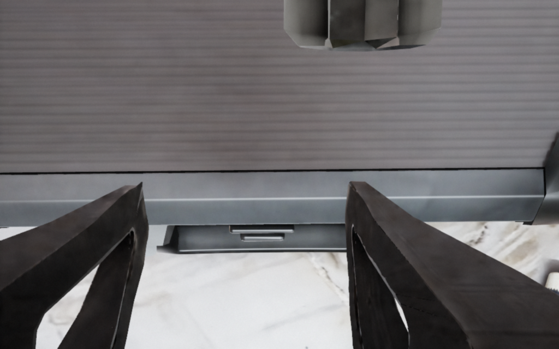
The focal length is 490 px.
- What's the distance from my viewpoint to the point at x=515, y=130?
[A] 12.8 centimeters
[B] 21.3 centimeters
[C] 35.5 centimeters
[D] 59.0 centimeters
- B
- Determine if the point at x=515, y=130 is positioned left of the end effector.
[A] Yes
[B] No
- B
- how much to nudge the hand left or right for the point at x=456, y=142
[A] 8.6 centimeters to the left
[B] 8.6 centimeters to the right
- B
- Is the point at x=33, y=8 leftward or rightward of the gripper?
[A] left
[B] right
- A
